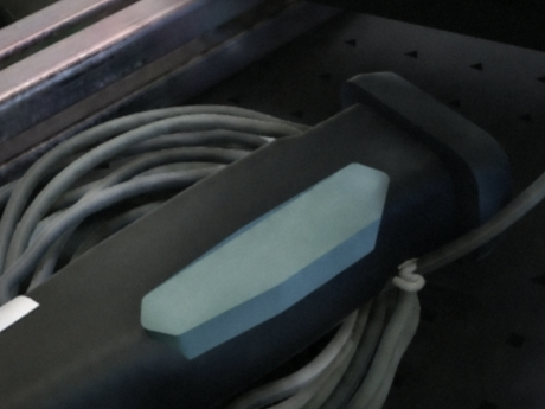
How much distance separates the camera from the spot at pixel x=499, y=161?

28.2 centimetres

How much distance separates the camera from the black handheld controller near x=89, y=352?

24.9 centimetres

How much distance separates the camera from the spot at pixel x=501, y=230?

28.9 centimetres

